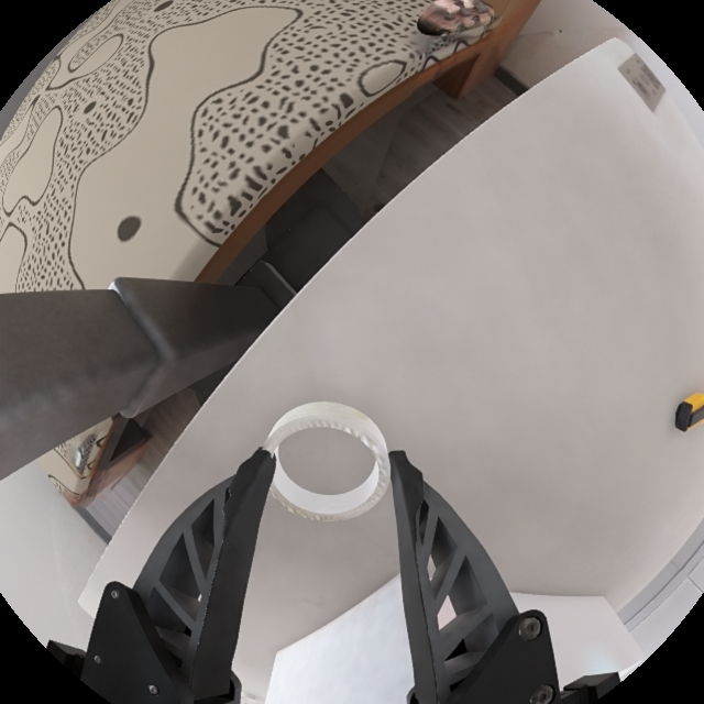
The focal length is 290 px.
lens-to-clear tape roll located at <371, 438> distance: 9.0 centimetres.
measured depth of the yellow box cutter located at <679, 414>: 13.5 centimetres.
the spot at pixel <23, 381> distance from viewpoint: 9.3 centimetres.
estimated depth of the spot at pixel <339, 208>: 75.0 centimetres.
